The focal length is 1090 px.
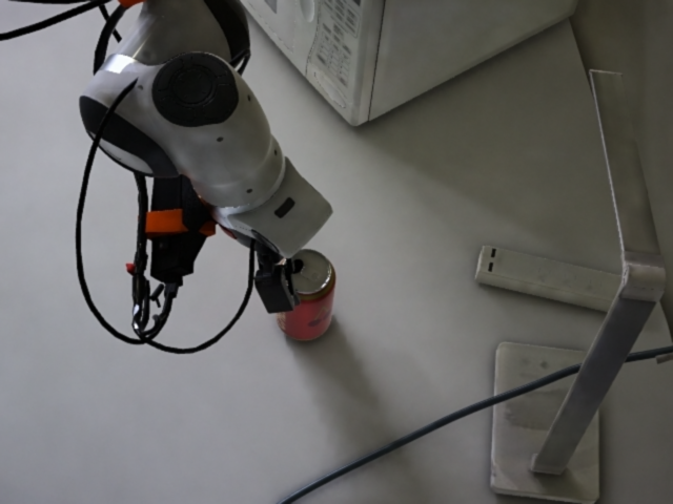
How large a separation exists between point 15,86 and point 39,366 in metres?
0.404

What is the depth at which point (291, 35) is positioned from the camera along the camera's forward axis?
1.405 m

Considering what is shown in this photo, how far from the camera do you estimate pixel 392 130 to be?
1428 mm

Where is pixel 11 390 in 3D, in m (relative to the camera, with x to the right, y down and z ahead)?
(-0.369, 0.157, 1.231)

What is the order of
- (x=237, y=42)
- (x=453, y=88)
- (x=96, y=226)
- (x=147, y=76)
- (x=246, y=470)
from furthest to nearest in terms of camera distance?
(x=453, y=88) → (x=96, y=226) → (x=246, y=470) → (x=237, y=42) → (x=147, y=76)

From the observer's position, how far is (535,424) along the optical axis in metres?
1.226

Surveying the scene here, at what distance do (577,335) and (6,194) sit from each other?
721mm

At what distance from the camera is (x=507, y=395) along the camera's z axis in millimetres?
1143

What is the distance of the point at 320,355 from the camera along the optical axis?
127.1 centimetres

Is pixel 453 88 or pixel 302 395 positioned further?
pixel 453 88

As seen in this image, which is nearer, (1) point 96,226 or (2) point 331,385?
(2) point 331,385

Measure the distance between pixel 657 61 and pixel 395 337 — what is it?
1.481 ft

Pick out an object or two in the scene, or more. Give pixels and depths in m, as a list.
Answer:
- white desk lamp (556, 420): 1.102 m
- white power strip (517, 270): 1.307 m

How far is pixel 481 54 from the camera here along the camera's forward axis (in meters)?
1.449

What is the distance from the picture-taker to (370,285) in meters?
1.318

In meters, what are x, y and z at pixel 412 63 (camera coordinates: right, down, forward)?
(0.095, -0.236, 1.360)

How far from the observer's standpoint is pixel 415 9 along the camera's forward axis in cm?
126.2

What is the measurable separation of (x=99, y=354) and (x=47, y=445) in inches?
4.70
